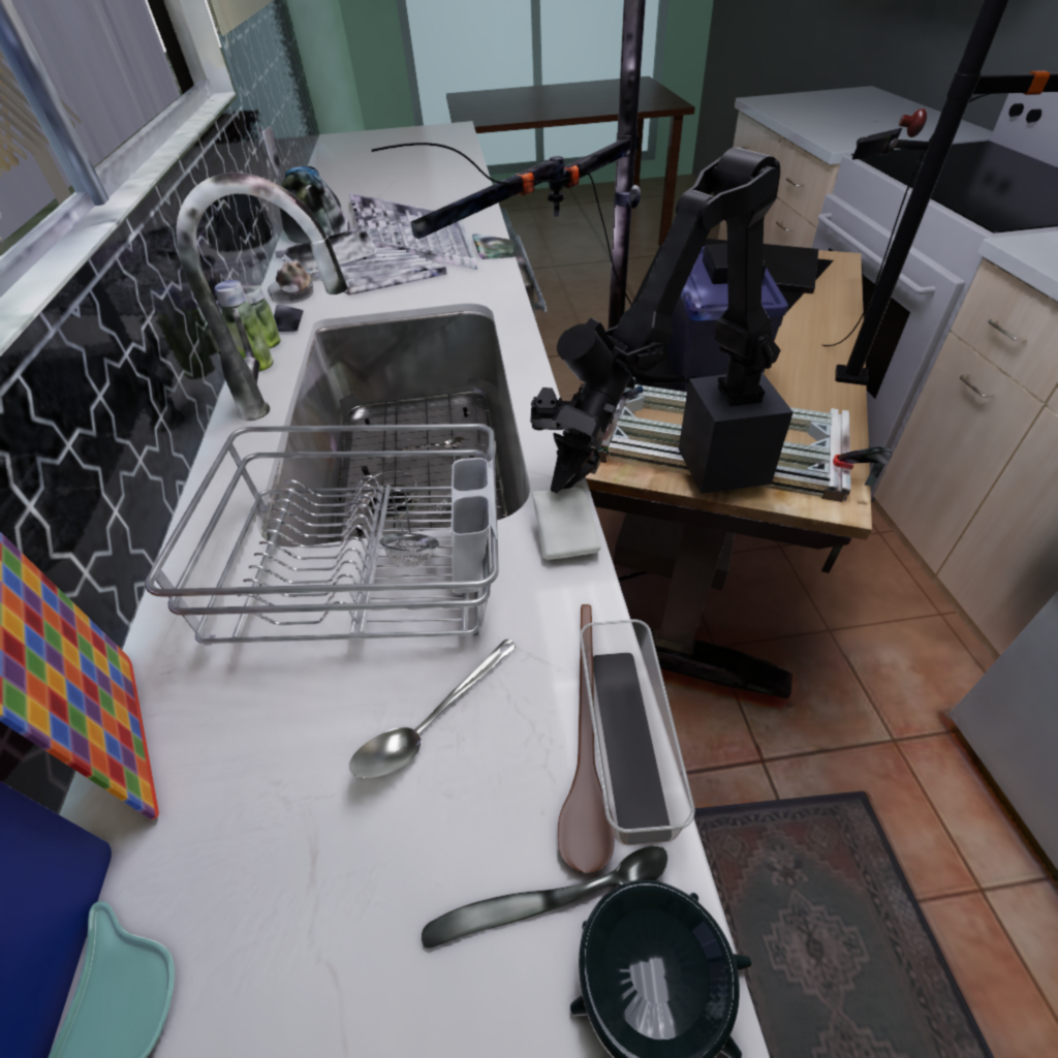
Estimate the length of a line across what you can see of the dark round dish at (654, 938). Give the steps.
True size ≈ 12.5 cm
Edges: (578, 963), (738, 980)
Size in pixels = √((738 - 578)² + (980 - 963)²) = 161 px
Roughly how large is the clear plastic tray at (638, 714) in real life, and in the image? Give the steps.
True size ≈ 23.4 cm
Edges: (621, 620), (655, 842)
Size in pixels = √((655 - 621)² + (842 - 620)²) = 225 px
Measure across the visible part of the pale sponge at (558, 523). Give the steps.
True size ≈ 7.7 cm
Edges: (538, 527), (592, 517)
Size in pixels = √((592 - 538)² + (527 - 517)²) = 55 px
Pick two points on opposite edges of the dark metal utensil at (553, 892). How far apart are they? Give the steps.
True size ≈ 23.1 cm
Edges: (421, 932), (667, 859)
Size in pixels = √((667 - 421)² + (932 - 859)²) = 257 px
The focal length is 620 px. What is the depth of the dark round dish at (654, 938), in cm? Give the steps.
Distance = focal length × true size / size in pixels = 620 × 12.5 / 161 = 48.1 cm
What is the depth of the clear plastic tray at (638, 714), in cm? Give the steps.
Distance = focal length × true size / size in pixels = 620 × 23.4 / 225 = 64.5 cm
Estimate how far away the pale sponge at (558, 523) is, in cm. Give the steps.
Distance = focal length × true size / size in pixels = 620 × 7.7 / 55 = 86.8 cm
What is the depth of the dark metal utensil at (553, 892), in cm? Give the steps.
Distance = focal length × true size / size in pixels = 620 × 23.1 / 257 = 55.7 cm
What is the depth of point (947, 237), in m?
1.702
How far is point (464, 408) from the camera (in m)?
1.524
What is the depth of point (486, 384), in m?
1.558
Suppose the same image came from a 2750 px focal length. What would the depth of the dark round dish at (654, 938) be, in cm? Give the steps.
Distance = focal length × true size / size in pixels = 2750 × 12.5 / 161 = 213.5 cm
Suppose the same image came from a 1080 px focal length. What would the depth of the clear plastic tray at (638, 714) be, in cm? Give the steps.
Distance = focal length × true size / size in pixels = 1080 × 23.4 / 225 = 112.3 cm
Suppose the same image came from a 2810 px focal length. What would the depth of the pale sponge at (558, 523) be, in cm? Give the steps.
Distance = focal length × true size / size in pixels = 2810 × 7.7 / 55 = 393.4 cm
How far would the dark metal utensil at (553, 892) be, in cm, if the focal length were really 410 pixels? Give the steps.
Distance = focal length × true size / size in pixels = 410 × 23.1 / 257 = 36.9 cm
